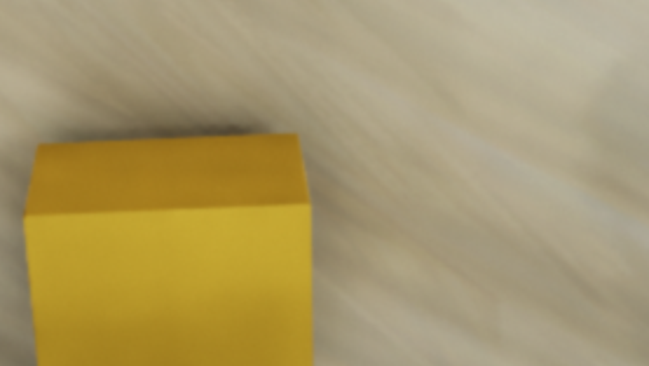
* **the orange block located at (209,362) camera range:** 17.7 centimeters
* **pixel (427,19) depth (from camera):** 18.7 centimeters
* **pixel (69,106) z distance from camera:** 18.8 centimeters
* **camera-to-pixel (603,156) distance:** 19.8 centimeters
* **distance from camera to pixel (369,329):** 20.6 centimeters
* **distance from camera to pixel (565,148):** 19.7 centimeters
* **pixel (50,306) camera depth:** 17.2 centimeters
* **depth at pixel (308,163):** 19.4 centimeters
